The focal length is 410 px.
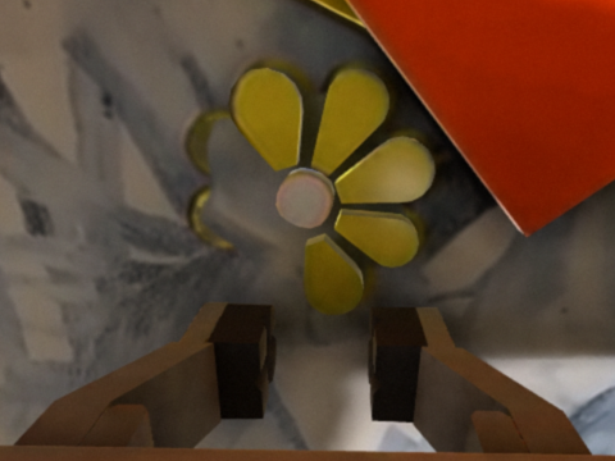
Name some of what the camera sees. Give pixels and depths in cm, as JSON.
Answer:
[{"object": "white disc", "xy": [305, 205], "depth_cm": 8.6}]

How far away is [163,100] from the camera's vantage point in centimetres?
8.7

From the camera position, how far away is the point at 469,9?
6.3 cm

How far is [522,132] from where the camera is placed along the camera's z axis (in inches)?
2.65

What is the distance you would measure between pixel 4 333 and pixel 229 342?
7.1 centimetres

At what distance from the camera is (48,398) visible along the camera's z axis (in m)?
0.116

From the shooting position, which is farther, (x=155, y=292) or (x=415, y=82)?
(x=155, y=292)

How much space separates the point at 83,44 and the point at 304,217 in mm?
54

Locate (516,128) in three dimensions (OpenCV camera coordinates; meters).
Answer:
(0.036, -0.017, 0.067)

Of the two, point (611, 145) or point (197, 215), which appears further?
point (197, 215)

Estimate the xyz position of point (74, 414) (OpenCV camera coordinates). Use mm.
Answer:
(-31, 25, 58)

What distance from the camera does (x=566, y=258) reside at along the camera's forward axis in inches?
3.44

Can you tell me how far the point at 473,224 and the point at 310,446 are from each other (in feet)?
0.246

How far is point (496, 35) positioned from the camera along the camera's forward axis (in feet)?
0.208

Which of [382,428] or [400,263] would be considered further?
[382,428]

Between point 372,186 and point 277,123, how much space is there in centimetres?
2.2

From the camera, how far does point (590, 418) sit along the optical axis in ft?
0.328

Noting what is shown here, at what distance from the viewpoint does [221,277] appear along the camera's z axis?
0.099m
